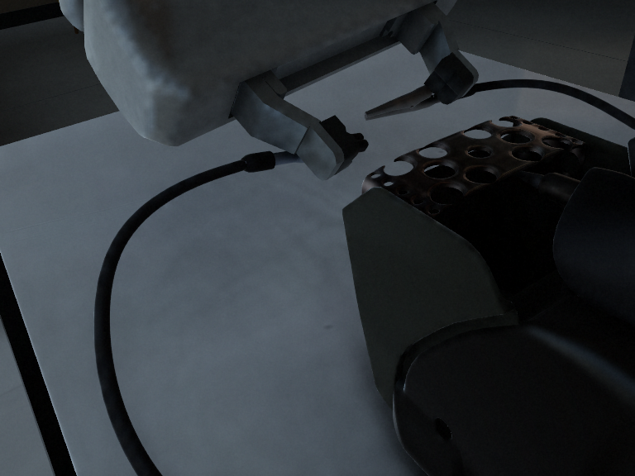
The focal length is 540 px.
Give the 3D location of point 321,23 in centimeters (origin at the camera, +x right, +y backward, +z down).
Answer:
(0.2, -22.9, -9.1)

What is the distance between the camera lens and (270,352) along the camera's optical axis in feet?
0.718

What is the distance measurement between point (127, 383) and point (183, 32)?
0.444 ft

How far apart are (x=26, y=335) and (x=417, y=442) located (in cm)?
118.8

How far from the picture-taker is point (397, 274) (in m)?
0.145

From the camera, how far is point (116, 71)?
20.2cm

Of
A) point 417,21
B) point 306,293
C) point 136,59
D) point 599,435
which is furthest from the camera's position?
point 417,21

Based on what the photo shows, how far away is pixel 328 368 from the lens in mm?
210

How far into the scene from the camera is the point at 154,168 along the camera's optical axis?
1.162ft

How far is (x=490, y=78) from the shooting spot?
43.4cm

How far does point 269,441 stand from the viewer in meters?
0.186

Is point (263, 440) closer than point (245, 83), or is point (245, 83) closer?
point (263, 440)

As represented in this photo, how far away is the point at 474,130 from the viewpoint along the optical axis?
0.362m

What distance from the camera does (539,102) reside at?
390 millimetres

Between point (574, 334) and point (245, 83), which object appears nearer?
point (574, 334)

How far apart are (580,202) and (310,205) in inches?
8.04

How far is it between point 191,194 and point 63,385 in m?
0.141

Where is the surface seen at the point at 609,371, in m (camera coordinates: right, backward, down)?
(0.054, -0.101, 0.025)

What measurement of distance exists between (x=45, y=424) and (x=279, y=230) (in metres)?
0.885

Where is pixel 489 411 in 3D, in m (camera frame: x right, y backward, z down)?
(0.042, -0.133, 0.043)

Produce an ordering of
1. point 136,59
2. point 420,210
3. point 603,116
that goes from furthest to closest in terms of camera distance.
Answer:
point 603,116
point 136,59
point 420,210

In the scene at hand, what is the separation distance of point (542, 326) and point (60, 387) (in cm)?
18.3

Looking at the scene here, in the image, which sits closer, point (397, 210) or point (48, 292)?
point (397, 210)
